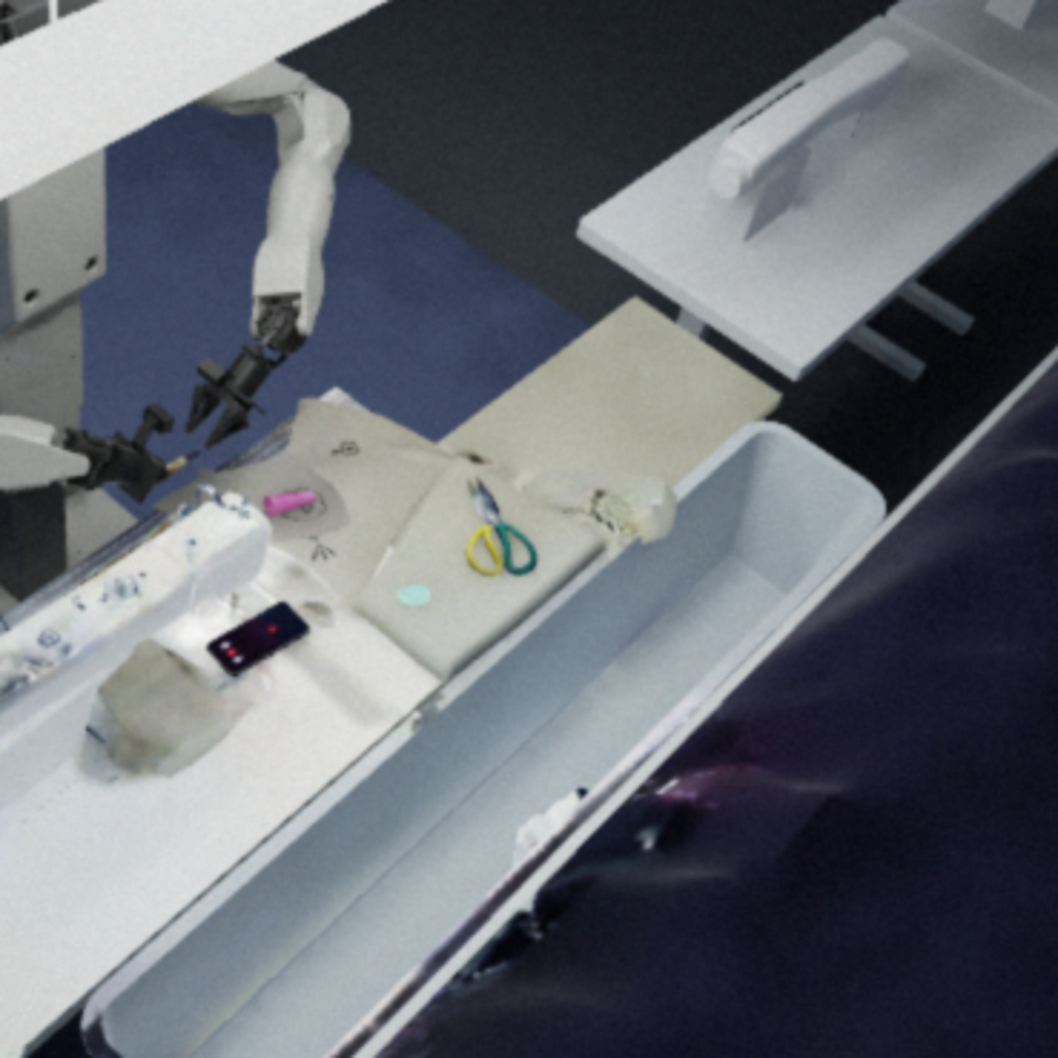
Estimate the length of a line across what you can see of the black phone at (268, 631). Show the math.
True size ≈ 15.6 cm
Endpoints: (217, 662), (298, 615)
Size in pixels = √((298 - 217)² + (662 - 615)²) = 94 px
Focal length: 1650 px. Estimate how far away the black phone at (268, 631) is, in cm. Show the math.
Distance from the camera = focal length · true size / size in pixels = 1650 · 15.6 / 94 = 273.8 cm
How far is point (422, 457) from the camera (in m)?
2.895
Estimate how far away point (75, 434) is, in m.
2.371
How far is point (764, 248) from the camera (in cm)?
339.3
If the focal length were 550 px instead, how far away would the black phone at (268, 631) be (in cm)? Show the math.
Distance from the camera = focal length · true size / size in pixels = 550 · 15.6 / 94 = 91.3 cm
